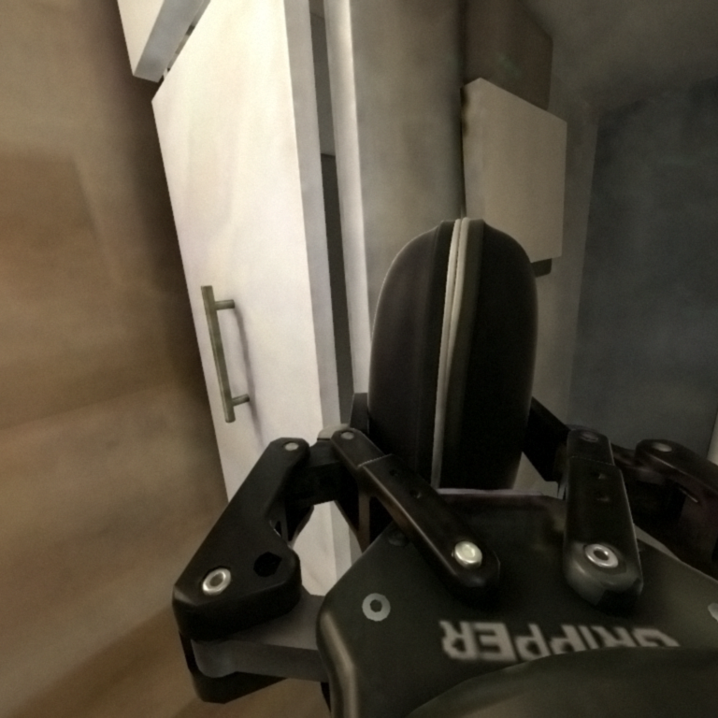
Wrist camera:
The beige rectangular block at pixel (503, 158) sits 21.4 centimetres from the gripper's fingertips.
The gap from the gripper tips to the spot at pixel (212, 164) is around 27.4 centimetres.
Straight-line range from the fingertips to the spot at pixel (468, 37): 26.3 centimetres.
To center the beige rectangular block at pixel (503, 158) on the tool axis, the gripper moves 6.6 centimetres to the right and 14.0 centimetres up.
